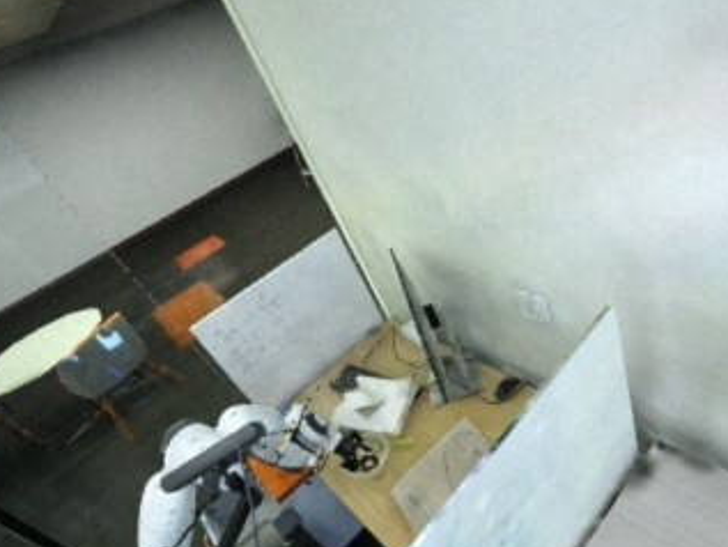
Question: what is distance of the computer monitor at pixel (430, 316) to the camera
Answer: 5.5 ft

Question: What depth would a depth sensor at the camera report for the crumpled white paper at pixel (364, 407)?
Answer: 6.3 ft

Question: In this picture, how far from the camera is the spot at pixel (540, 311)?
Answer: 4.7 ft

Question: distance from the spot at pixel (540, 311) to the crumpled white paper at pixel (364, 407)?
Answer: 2.8 ft

Question: Give me the range from the camera to the spot at pixel (191, 504).
Answer: 3.7 ft

Question: Looking at this photo, what's the depth of the spot at pixel (517, 389)?
Answer: 5.5 ft

Question: Quick one: how much further out is the spot at pixel (499, 173) than the spot at pixel (589, 97)?
Answer: 1.1 ft

